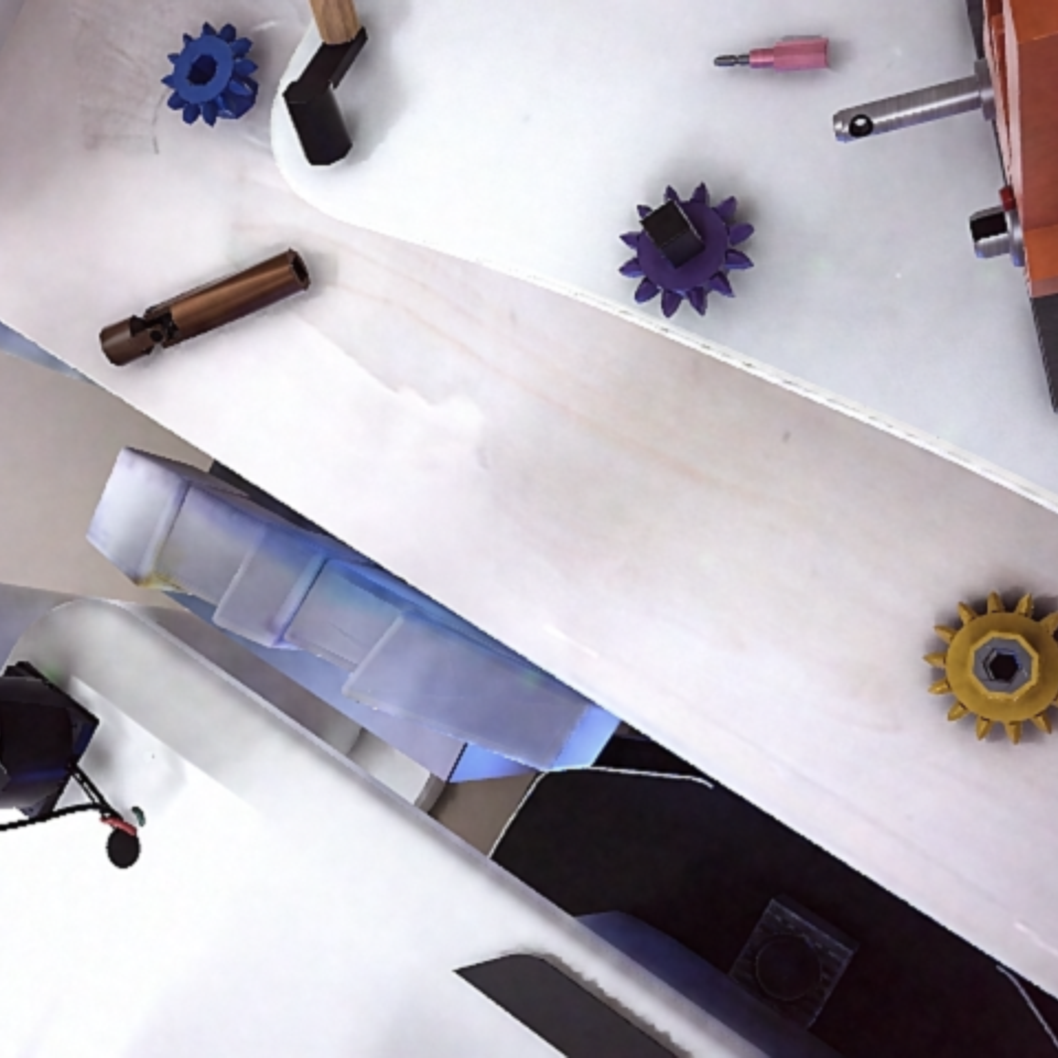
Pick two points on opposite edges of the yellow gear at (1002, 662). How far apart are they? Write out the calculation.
Actual size ≈ 5.6 cm
Endpoints: (959, 601), (1051, 730)
Size in pixels = sqrt((1051 - 959)^2 + (730 - 601)^2) = 158 px
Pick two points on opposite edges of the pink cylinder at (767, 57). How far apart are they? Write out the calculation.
Actual size ≈ 4.4 cm
Endpoints: (714, 62), (830, 52)
Size in pixels = sqrt((830 - 714)^2 + (62 - 52)^2) = 116 px
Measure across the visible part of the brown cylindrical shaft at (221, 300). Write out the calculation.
Actual size ≈ 11.0 cm
Endpoints: (103, 350), (306, 266)
Size in pixels = sqrt((306 - 103)^2 + (350 - 266)^2) = 220 px
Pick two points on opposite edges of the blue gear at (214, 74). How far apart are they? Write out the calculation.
Actual size ≈ 3.9 cm
Endpoints: (174, 71), (255, 79)
Size in pixels = sqrt((255 - 174)^2 + (79 - 71)^2) = 81 px
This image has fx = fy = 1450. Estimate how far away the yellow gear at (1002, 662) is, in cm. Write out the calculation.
Distance = focal length * actual size / size in pixels = 1450 * 5.6 / 158 = 51.4 cm
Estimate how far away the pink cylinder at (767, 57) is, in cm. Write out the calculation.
Distance = focal length * actual size / size in pixels = 1450 * 4.4 / 116 = 55.0 cm
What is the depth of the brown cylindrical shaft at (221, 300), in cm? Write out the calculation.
Distance = focal length * actual size / size in pixels = 1450 * 11.0 / 220 = 72.5 cm
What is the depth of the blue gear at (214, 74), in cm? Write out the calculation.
Distance = focal length * actual size / size in pixels = 1450 * 3.9 / 81 = 69.8 cm
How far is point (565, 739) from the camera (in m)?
0.87
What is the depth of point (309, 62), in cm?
61.6
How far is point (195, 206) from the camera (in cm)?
72.6
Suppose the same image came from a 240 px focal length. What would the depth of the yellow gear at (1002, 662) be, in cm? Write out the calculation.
Distance = focal length * actual size / size in pixels = 240 * 5.6 / 158 = 8.5 cm
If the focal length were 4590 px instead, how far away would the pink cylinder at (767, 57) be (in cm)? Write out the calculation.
Distance = focal length * actual size / size in pixels = 4590 * 4.4 / 116 = 174.1 cm
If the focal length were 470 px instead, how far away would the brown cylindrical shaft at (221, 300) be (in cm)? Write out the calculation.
Distance = focal length * actual size / size in pixels = 470 * 11.0 / 220 = 23.5 cm
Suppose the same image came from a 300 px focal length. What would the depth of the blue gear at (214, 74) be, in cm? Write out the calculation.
Distance = focal length * actual size / size in pixels = 300 * 3.9 / 81 = 14.4 cm
